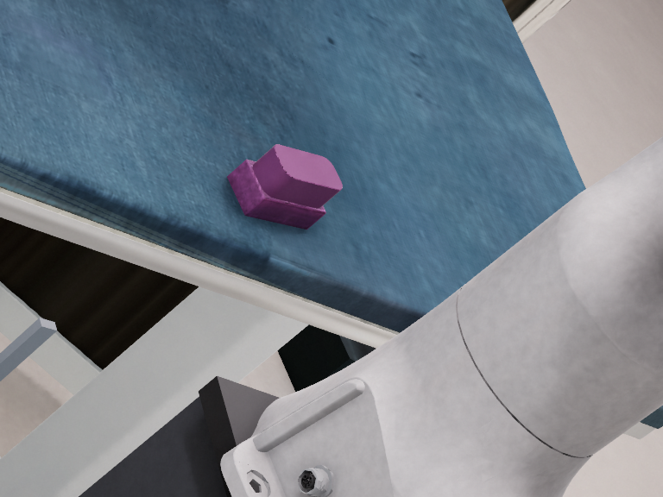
**Question:** Distance of the purple toy block located at (293,178) from the lens? Measure in feet. A rough figure will do.
**Answer:** The depth is 4 feet.

**Question:** Estimate how far from the lens the point at (375,83) is. Measure in feet. A rough figure will do.
**Answer:** Somewhere near 5 feet.

**Question:** I'm checking: the point at (483,37) further than 3 feet from the camera?
**Answer:** Yep.

**Question:** How far do you reckon the purple toy block located at (293,178) is from the point at (483,37)? Measure in feet. A rough figure will do.
**Answer:** About 2 feet.

